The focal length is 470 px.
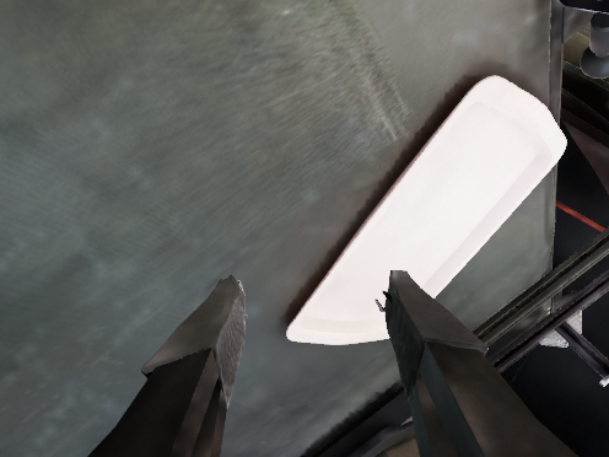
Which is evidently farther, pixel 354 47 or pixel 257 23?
pixel 354 47

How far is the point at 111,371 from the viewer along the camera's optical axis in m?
0.275

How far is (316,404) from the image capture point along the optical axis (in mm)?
471

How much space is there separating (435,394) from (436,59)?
7.63 inches

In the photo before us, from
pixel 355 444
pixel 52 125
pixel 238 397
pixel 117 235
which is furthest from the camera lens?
pixel 355 444

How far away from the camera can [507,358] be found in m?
0.695

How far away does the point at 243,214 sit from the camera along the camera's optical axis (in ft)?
0.803

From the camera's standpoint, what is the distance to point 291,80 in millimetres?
206

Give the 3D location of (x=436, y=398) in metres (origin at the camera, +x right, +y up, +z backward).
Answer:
(0.027, -0.034, -0.094)

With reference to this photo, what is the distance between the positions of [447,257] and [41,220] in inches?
12.01

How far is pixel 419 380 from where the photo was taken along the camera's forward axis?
10.7cm

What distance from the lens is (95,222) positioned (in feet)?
0.669

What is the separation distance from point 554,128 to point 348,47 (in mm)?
187

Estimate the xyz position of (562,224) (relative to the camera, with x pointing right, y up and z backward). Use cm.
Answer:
(44.7, 0.7, -80.8)

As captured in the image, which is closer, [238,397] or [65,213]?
[65,213]

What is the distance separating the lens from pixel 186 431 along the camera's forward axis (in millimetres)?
83

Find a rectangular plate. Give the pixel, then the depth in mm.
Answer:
[506,165], 341 mm

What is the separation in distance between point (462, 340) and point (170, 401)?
0.195 ft
